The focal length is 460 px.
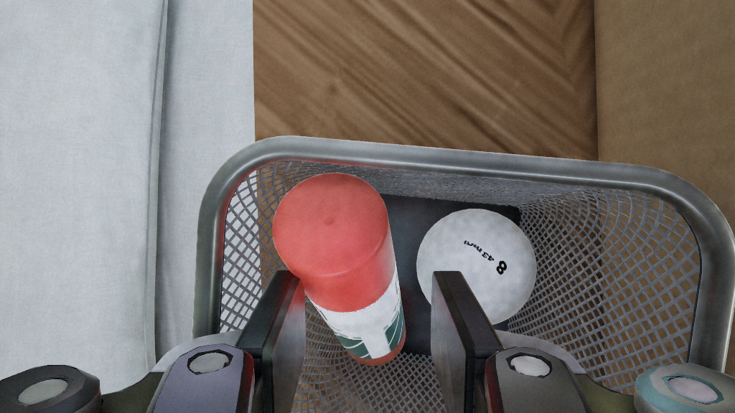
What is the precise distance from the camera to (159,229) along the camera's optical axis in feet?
1.898

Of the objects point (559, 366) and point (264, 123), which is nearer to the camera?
point (559, 366)

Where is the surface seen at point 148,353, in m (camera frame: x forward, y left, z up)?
(0.534, 0.254, -0.170)

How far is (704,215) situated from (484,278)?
0.076 m

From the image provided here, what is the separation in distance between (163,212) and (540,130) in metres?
0.510

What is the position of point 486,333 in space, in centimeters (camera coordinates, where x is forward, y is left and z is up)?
(7.7, -2.0, -2.1)

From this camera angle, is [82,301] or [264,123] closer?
[264,123]

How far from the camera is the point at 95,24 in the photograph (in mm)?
502

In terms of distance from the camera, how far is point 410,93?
19.1cm

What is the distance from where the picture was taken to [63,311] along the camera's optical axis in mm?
471

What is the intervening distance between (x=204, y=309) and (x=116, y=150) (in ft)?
1.605

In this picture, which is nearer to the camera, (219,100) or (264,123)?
(264,123)

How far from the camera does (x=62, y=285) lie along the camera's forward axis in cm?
47.3

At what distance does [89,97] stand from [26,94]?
5.9 centimetres

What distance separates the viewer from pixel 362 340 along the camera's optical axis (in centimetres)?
14.4

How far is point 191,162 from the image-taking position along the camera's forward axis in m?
0.561

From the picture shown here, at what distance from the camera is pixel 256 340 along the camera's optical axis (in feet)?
0.244
